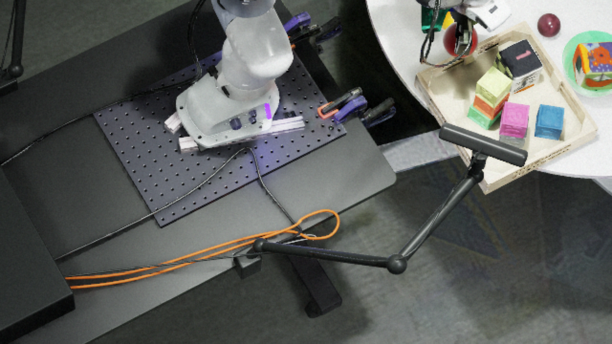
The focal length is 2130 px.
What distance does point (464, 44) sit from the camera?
4.392 m

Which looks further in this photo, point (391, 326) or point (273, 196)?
point (391, 326)

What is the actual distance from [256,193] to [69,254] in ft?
1.368

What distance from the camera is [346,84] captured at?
5489 mm

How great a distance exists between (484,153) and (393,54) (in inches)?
26.55

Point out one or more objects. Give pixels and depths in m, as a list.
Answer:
- dark purple plum (548,25): 4.692 m
- blue block (551,125): 4.578 m
- light green block (488,89): 4.485 m
- pink block (511,111): 4.528 m

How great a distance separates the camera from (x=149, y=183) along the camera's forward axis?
4503mm

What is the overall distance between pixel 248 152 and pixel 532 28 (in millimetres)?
714

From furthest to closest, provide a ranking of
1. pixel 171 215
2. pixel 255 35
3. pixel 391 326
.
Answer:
pixel 391 326 → pixel 171 215 → pixel 255 35

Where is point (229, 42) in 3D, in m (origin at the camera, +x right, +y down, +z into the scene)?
(-0.158, -0.266, 4.364)

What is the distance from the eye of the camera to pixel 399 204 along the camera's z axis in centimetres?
535.5

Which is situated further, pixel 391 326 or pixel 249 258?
pixel 391 326

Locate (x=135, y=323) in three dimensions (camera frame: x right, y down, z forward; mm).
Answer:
(-416, 369, 5185)

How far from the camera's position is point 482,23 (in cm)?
431.4

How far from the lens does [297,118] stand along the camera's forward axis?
4559mm

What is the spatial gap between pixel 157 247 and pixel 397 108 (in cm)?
119.4

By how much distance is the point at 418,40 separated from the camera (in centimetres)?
471.3

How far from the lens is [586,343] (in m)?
5.227
